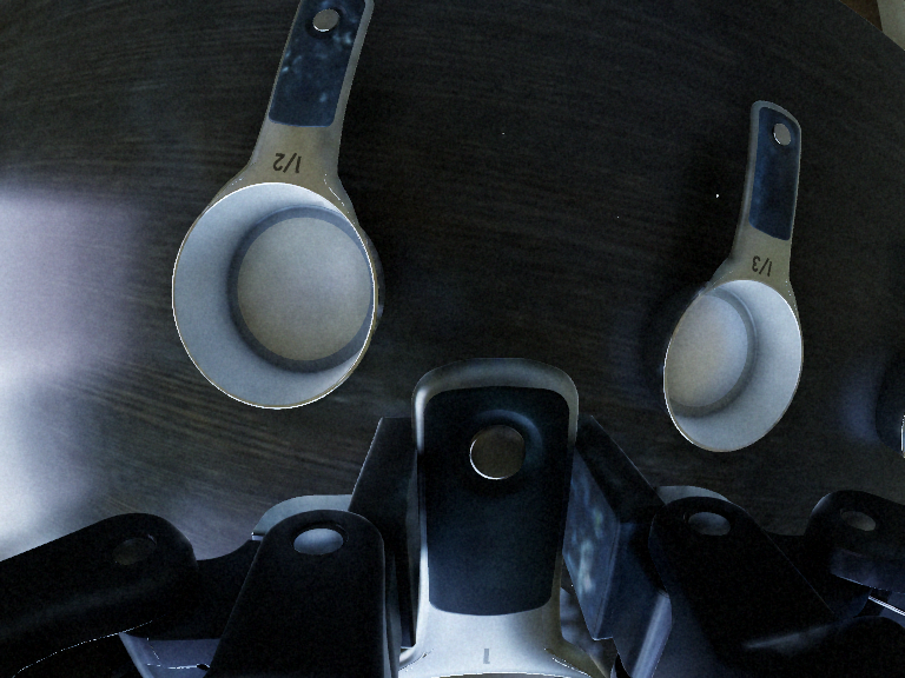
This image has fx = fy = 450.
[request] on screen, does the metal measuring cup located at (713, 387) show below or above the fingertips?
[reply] Above.
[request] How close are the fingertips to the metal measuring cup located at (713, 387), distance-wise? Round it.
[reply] 13 cm.
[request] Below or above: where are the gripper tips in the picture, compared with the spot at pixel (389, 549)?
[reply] Above.
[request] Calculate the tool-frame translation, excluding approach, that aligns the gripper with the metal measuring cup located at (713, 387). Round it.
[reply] Right 10 cm / down 1 cm.
